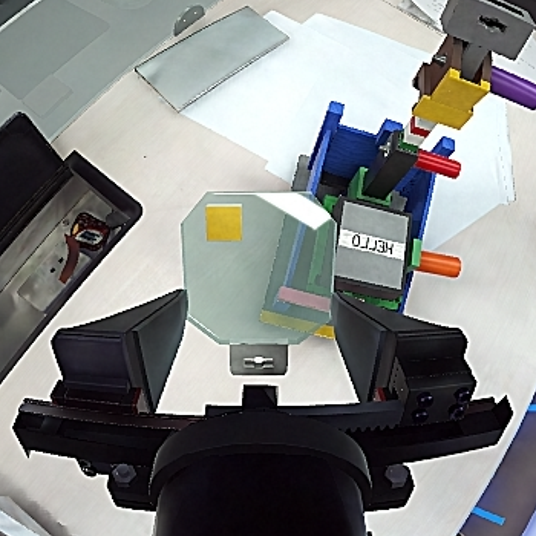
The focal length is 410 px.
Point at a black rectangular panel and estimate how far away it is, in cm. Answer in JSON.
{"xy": [3, 193], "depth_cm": 36.7}
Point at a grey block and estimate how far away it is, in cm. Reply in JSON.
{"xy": [463, 9], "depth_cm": 15.7}
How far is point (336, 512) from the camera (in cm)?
7.5
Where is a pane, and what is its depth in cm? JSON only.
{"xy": [244, 254], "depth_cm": 19.2}
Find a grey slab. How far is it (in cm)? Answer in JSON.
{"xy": [204, 72], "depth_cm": 46.0}
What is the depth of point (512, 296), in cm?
39.5
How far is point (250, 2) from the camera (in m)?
0.519
